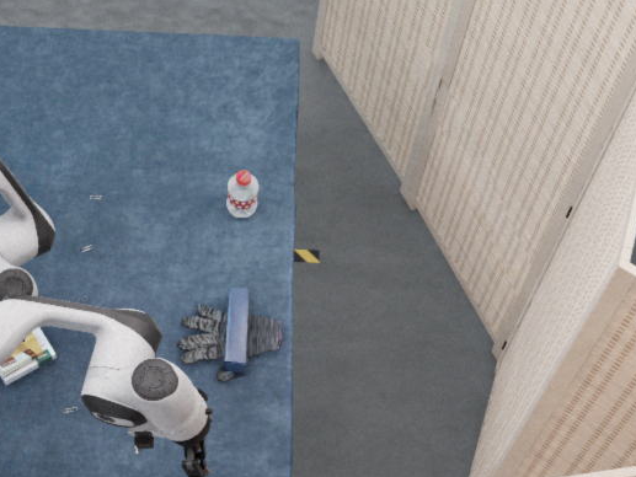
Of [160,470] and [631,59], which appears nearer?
[631,59]

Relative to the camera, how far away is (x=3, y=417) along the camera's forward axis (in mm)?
3330

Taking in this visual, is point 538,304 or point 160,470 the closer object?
point 160,470

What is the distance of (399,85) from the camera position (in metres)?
4.112

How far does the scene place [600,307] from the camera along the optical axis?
2.613 meters

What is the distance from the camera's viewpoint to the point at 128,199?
11.648ft

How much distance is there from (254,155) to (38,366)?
644mm

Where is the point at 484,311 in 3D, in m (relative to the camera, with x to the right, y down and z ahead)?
(0.408, 0.180, 4.200)

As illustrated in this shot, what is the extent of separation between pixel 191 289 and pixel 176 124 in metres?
0.382

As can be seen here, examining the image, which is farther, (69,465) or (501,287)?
(501,287)

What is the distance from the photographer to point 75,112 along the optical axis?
142.80 inches

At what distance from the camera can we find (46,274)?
3.464 meters

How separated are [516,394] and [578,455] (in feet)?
1.419

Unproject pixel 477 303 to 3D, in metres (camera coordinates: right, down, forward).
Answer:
(0.394, 0.159, 4.215)

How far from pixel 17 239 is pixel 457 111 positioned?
118.8 cm

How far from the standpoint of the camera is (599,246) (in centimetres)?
282.1

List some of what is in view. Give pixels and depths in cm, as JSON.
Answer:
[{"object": "clear bottle", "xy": [245, 198], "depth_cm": 345.7}, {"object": "grey striped glove", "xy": [214, 330], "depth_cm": 343.5}, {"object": "blue box", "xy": [239, 344], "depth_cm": 337.5}]

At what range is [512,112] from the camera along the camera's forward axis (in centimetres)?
355.9
